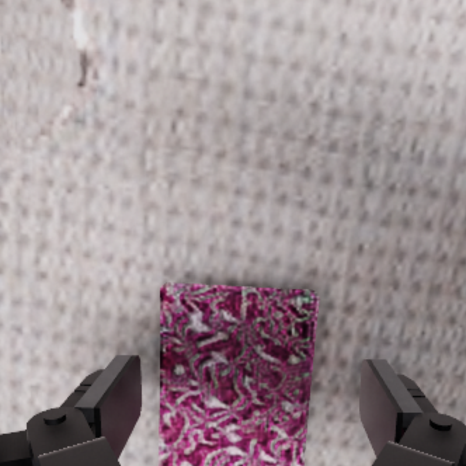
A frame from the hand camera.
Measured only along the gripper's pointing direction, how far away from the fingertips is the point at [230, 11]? 1.9 cm forward.
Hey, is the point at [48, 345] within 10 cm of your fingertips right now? Yep.
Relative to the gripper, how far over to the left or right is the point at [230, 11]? About 0.7 cm to the left, I think.
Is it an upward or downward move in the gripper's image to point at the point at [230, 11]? Nudge it up.
